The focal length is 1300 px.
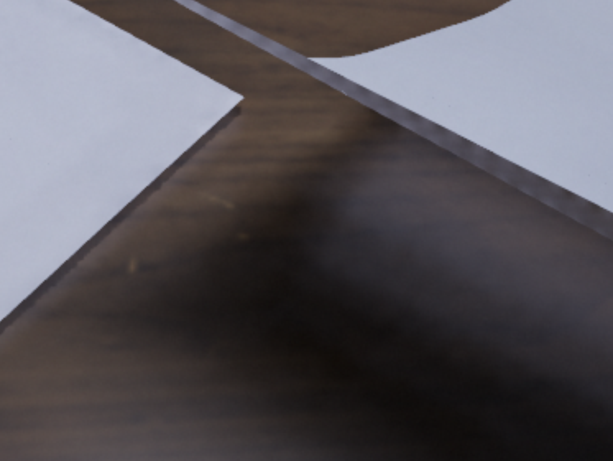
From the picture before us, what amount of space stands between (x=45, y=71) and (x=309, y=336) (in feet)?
0.284

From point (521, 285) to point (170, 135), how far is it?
7.8 centimetres

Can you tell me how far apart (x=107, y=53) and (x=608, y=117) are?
0.355ft

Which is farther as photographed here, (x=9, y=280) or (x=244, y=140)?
(x=244, y=140)

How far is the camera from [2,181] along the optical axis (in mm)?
259

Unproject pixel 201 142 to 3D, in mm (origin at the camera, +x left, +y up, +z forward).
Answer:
(22, 18, 271)

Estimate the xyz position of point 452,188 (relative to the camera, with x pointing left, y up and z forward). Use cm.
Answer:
(-3.0, 0.9, 26.5)

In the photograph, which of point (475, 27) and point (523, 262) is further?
point (475, 27)

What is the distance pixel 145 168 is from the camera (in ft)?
0.861

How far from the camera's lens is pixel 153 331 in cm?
24.1

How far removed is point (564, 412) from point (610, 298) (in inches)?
1.10

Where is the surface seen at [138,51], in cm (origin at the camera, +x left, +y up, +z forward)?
(3.7, 3.9, 28.4)

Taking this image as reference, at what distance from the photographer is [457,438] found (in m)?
0.228

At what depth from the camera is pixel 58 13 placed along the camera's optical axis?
0.291m

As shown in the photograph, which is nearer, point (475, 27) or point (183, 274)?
point (183, 274)

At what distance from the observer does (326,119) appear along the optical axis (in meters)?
0.276

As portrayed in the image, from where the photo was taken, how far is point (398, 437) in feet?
0.750

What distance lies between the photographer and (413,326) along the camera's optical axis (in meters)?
0.243

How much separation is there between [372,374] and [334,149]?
56 mm

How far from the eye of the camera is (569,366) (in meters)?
0.238

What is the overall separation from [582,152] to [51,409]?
112mm
